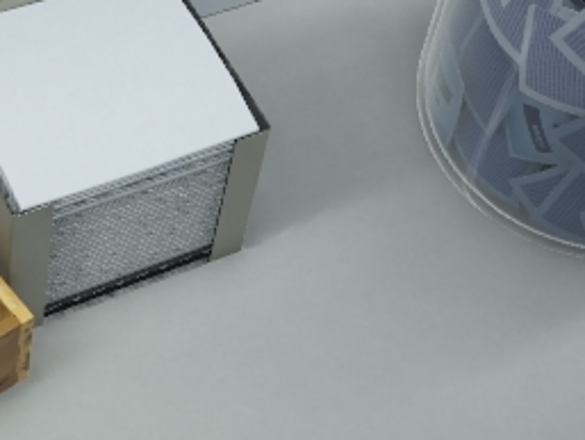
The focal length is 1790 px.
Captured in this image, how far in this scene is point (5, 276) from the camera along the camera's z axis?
90.4 centimetres

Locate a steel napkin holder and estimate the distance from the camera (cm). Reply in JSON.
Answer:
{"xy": [126, 124], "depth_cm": 89.9}

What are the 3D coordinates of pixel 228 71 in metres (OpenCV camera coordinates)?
(-0.033, -0.077, 0.937)

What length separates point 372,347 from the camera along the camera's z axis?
0.981 meters

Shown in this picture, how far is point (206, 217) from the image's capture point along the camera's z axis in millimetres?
961

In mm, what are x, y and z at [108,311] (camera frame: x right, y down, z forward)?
(-98, 49, 968)

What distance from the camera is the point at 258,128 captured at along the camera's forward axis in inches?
36.03

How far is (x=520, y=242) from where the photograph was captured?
103.8 cm

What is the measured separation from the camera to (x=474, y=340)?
39.12 inches

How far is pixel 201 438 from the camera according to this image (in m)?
0.932

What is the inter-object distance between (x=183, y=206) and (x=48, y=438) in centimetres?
13.6

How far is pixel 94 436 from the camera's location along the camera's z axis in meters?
0.924
